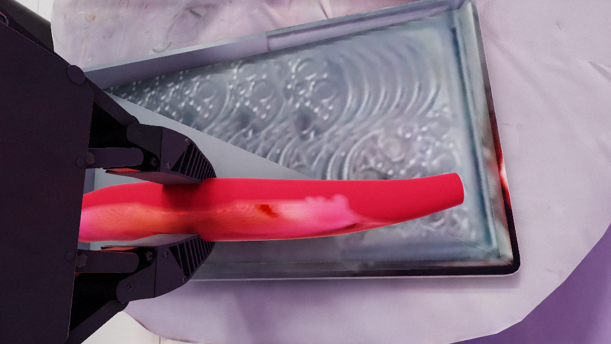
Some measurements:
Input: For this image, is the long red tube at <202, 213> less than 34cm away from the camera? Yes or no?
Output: yes
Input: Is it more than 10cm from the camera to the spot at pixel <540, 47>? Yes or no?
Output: yes
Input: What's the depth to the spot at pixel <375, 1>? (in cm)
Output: 21.2cm
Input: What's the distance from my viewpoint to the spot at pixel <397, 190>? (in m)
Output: 0.141m
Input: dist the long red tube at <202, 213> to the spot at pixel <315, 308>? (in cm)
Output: 10.8cm
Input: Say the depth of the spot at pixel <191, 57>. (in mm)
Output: 210mm
